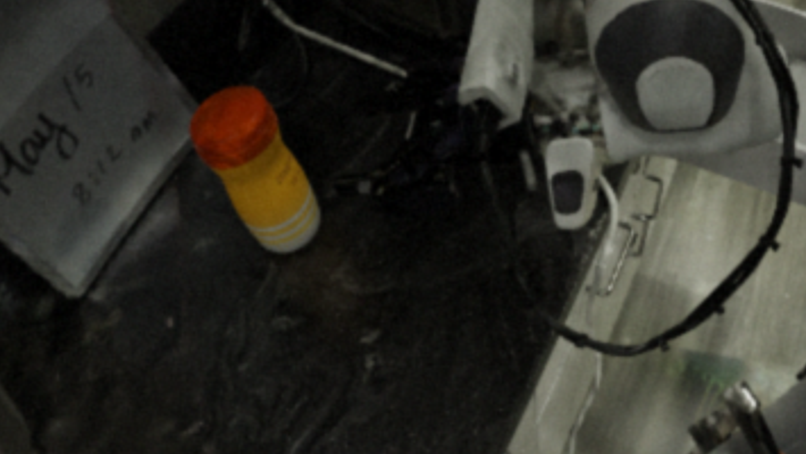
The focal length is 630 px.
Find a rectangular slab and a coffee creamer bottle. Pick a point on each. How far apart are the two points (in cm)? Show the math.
Rectangular slab: pixel (30, 60), depth ~ 48.9 cm
Coffee creamer bottle: pixel (271, 203), depth ~ 53.3 cm
Difference across the image ~ 32.4 cm
Depth difference = 53.3 - 48.9 = 4.4 cm
Straight-line distance = sqrt(difference across the image**2 + depth difference**2) = sqrt(32.4**2 + 4.4**2) = 32.7 cm
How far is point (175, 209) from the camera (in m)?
0.650
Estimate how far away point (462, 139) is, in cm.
44.6
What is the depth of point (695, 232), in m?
1.590
